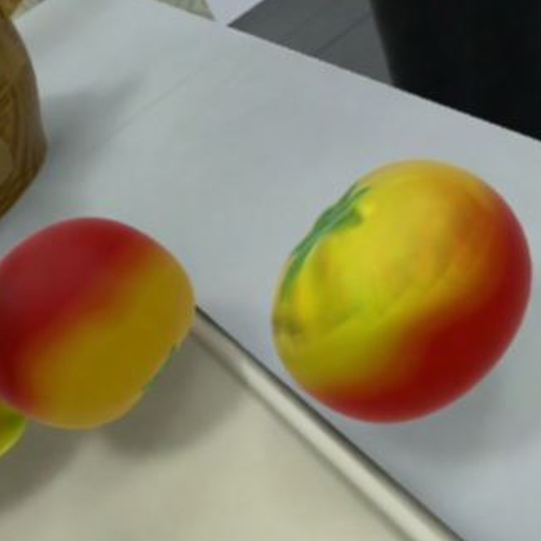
<question>What's the distance from my viewpoint to the point at (211,449) (mm)? Number only.</question>
<answer>168</answer>
<question>What's the distance from my viewpoint to the point at (37,348) (mm)? Number only.</question>
<answer>153</answer>
<question>What's the distance from my viewpoint to the point at (164,378) (mm)? Number only.</question>
<answer>203</answer>
<question>What's the distance from my viewpoint to the point at (439,60) (mm)? Number only.</question>
<answer>363</answer>
<question>What's the distance from my viewpoint to the point at (353,252) (mm)? Number only.</question>
<answer>110</answer>
